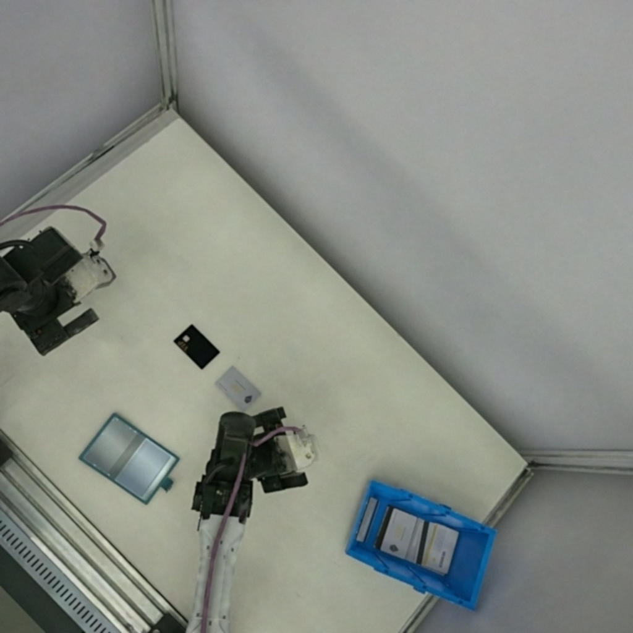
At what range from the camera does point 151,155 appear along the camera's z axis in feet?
4.078

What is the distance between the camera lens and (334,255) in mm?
1349

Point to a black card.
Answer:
[198,353]

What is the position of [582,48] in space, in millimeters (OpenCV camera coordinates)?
(265, -266, 559)

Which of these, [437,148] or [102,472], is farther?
[102,472]

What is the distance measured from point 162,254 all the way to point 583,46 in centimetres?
88.4

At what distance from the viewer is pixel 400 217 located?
3.349 feet

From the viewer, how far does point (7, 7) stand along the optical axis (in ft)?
2.686

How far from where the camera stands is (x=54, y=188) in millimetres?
1226

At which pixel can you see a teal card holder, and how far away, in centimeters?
[130, 465], 108.3 centimeters

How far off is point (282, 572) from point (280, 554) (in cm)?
3.3

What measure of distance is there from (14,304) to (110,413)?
1.448 ft

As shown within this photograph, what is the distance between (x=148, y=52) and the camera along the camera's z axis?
115.8 centimetres

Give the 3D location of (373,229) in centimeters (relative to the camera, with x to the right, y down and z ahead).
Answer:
(11.3, -17.4, 112.4)

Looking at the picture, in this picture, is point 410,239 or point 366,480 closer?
point 410,239

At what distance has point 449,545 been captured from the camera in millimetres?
1166

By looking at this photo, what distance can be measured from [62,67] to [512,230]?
2.704 feet

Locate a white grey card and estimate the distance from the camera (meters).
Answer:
(360, 535), 1.111 meters

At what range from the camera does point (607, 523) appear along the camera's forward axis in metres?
0.957

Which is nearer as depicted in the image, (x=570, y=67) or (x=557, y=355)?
(x=570, y=67)

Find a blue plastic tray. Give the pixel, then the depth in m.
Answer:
[460,577], 1.106 m
